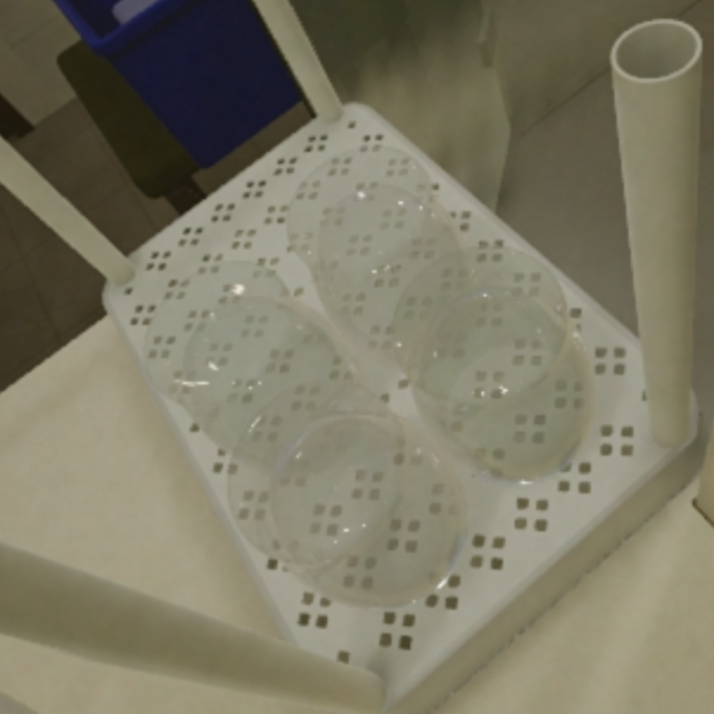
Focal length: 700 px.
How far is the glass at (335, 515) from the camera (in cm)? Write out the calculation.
True size ≈ 6.3 cm
Edges: (290, 573), (409, 422)
Size in the image = √((409 - 290)² + (573 - 422)²) = 192 px
Depth = focal length · true size / size in the image = 700 · 6.3 / 192 = 23.0 cm
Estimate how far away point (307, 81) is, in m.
0.395
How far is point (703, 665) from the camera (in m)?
0.275
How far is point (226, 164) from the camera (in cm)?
166.1
